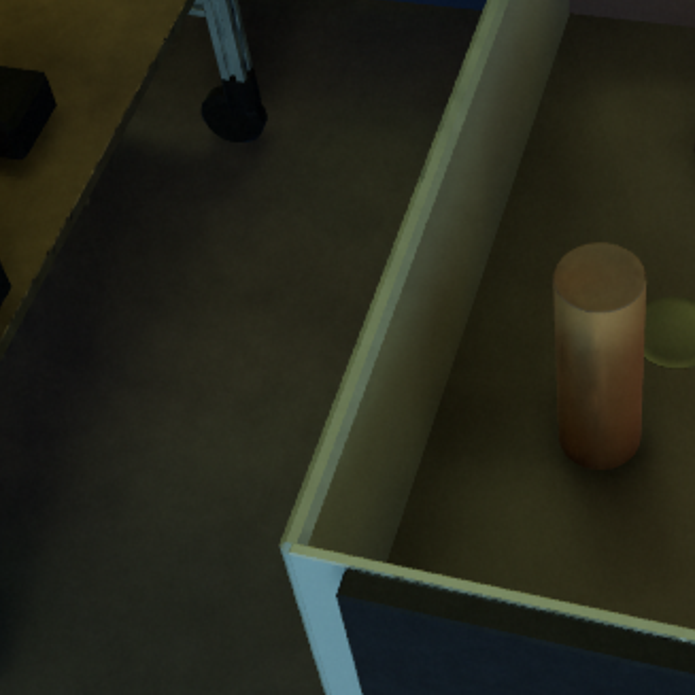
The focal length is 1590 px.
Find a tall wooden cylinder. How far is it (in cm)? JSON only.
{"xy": [591, 400], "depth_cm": 52.8}
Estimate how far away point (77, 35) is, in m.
1.168
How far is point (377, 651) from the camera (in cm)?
45.7
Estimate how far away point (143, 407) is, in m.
1.163
